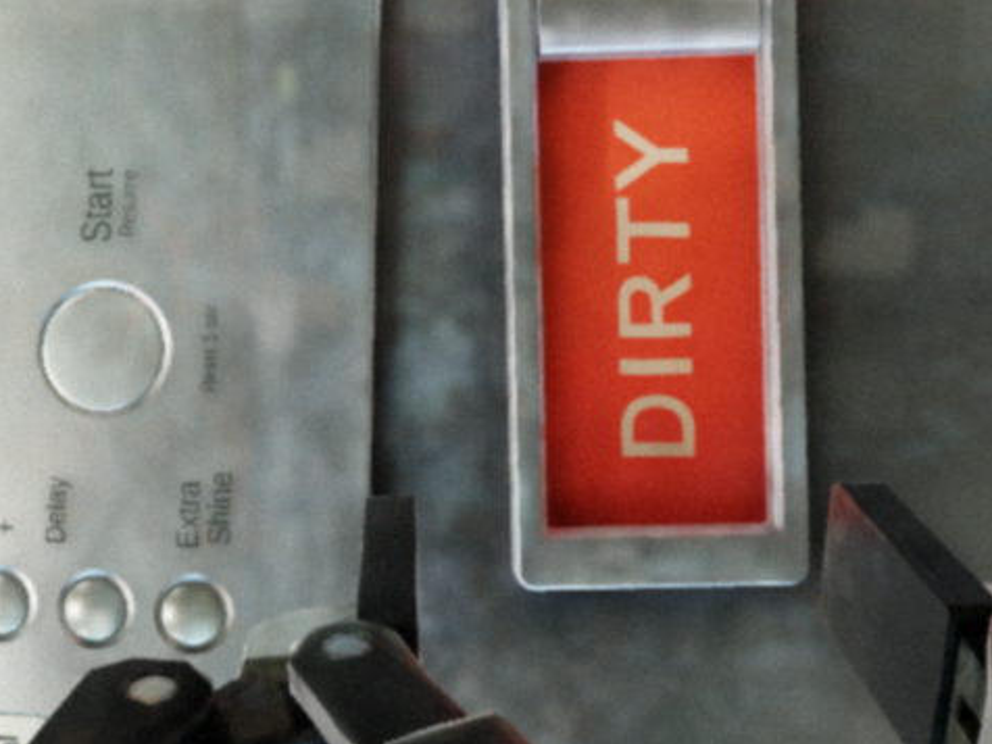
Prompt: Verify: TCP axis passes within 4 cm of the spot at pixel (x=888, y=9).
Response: No.

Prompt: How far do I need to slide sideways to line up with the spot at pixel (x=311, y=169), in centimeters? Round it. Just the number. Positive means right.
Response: -4

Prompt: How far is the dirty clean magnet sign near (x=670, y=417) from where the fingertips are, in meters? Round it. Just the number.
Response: 0.04

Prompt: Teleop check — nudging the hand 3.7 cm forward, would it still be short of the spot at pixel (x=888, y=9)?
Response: Yes.

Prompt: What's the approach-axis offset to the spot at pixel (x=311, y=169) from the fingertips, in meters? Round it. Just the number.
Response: 0.04

